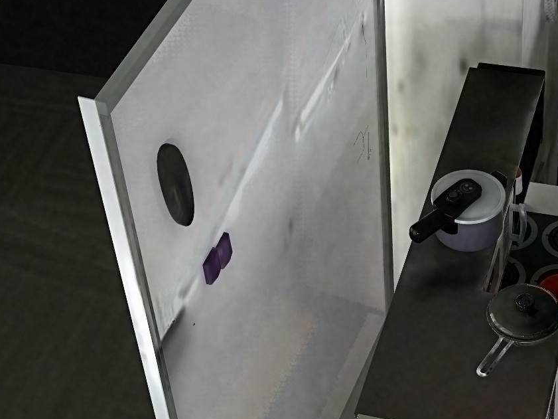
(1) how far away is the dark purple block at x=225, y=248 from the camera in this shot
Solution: 2.35 m.
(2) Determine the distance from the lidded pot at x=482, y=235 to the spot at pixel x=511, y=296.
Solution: 0.14 m.
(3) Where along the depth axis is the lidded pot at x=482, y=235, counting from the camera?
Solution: 2.40 m.
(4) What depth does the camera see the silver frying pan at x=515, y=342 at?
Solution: 2.26 m.
